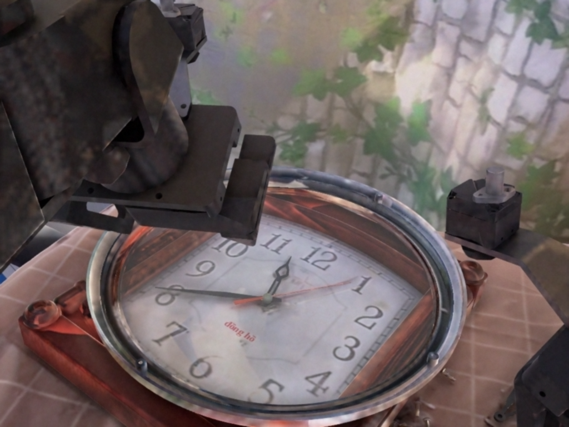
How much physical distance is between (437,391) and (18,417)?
0.978 feet

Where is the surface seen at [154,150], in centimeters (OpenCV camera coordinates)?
(-6.5, -3.1, 31.2)

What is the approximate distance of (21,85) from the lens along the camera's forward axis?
0.206m

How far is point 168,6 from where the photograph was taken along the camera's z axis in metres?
0.370

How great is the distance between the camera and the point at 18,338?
48.1 cm

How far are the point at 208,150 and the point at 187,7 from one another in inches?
4.11

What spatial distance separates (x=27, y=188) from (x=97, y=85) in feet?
0.188

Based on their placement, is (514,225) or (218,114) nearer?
(514,225)

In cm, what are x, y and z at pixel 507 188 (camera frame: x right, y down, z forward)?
(9.9, -1.1, 27.6)

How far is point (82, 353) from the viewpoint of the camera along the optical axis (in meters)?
0.432

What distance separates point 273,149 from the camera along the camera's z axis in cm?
36.6

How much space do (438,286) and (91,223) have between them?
274mm

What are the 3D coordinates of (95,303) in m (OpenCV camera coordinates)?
(-0.138, 0.066, 0.454)

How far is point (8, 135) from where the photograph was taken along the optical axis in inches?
7.69

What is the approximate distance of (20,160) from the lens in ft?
0.664

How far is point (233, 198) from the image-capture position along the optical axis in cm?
34.5

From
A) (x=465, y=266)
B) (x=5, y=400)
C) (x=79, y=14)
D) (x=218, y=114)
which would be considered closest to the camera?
(x=79, y=14)

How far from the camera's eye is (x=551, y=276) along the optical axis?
0.859 feet

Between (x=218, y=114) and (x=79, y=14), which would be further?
(x=218, y=114)

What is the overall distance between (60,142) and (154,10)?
0.079m

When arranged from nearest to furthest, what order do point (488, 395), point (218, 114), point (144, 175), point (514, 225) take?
point (514, 225) → point (144, 175) → point (218, 114) → point (488, 395)

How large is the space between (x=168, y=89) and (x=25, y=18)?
8.6cm
